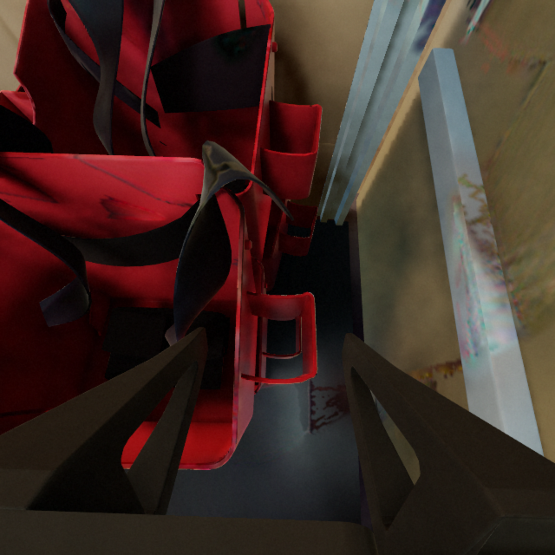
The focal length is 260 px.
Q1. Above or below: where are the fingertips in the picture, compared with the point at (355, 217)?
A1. below

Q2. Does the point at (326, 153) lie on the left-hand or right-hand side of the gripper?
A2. right

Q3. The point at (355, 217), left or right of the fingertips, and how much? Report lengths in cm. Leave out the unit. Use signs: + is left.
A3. -12.2

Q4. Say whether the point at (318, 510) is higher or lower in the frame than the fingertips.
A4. lower

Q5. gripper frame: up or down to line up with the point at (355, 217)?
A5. down

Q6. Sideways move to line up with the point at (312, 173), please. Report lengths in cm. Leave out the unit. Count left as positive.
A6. -2.3

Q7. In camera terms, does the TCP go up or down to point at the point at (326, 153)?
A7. up

